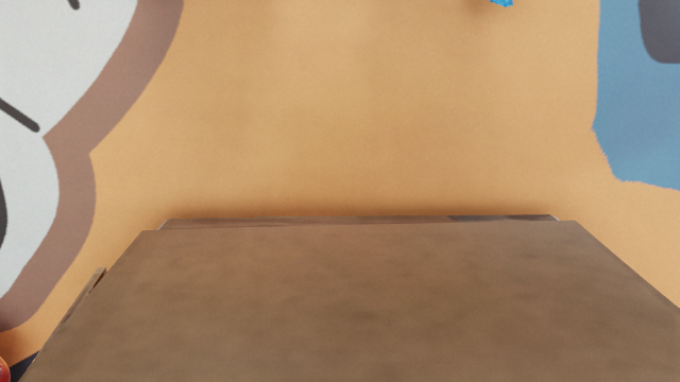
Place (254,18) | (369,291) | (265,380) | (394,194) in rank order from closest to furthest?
(265,380), (369,291), (254,18), (394,194)

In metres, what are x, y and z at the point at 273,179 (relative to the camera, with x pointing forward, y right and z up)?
(0.175, -0.024, 0.004)

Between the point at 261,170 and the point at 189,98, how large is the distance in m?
0.03

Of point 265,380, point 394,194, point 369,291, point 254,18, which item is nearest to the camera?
point 265,380

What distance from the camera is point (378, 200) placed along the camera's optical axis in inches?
7.02

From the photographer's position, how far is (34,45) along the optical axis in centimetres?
15.8

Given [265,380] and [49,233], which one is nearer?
[265,380]

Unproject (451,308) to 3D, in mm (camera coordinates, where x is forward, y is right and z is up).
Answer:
(113, 26, -27)

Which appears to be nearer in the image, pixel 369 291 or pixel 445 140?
pixel 369 291

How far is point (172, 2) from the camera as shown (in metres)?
0.15

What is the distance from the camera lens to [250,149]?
0.17 m

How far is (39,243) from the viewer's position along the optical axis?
18.0cm

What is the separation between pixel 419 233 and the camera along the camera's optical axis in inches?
5.89

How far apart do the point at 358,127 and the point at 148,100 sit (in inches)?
2.81

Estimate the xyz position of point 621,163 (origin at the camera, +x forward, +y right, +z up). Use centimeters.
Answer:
(17.6, 10.1, 1.0)

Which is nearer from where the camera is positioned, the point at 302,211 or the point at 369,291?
the point at 369,291

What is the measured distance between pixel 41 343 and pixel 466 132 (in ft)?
0.60

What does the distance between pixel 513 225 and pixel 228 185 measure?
0.10 meters

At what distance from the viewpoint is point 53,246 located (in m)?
0.18

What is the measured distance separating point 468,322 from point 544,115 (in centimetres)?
9.3

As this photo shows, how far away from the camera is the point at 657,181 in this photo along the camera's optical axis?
0.587 ft

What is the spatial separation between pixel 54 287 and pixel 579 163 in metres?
0.20

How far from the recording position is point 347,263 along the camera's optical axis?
0.13 metres
